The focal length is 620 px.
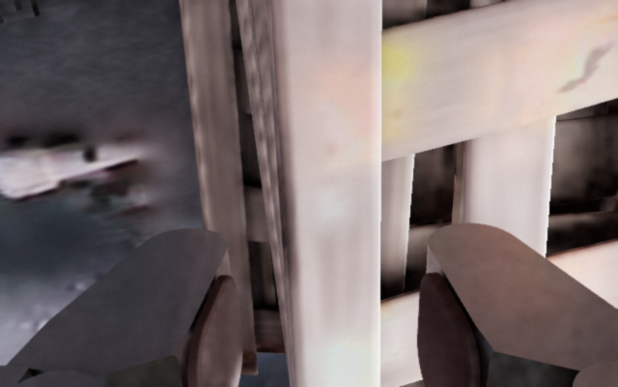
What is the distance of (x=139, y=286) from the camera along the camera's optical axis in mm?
129

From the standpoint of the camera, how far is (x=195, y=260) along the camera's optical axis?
137 mm

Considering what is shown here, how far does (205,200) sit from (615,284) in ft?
0.726

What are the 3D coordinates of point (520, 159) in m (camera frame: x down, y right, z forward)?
(-0.010, 0.064, 0.187)

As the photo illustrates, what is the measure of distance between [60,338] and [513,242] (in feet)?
0.316

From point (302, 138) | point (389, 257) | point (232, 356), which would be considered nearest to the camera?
point (232, 356)

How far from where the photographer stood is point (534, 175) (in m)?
0.190

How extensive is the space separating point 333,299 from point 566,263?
81mm

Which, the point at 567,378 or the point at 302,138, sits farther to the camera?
the point at 302,138

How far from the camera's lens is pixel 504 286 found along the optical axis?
125 millimetres

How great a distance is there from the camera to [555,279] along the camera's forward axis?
12.7cm

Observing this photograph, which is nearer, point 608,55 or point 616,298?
point 608,55

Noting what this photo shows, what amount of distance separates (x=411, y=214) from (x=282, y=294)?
0.120 m

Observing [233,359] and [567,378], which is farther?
[233,359]

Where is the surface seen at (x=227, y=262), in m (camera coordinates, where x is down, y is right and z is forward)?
(0.016, -0.019, 0.142)

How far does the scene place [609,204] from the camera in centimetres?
28.1

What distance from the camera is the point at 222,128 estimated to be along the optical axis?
344 mm

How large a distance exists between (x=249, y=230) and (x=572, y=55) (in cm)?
23.7

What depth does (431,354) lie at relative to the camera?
0.136 m

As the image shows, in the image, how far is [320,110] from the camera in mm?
161

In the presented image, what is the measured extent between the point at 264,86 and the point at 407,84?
0.375 ft

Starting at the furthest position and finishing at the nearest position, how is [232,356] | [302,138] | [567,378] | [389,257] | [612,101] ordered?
[612,101] → [389,257] → [302,138] → [232,356] → [567,378]

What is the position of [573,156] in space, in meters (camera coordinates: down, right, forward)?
(-0.014, 0.103, 0.243)
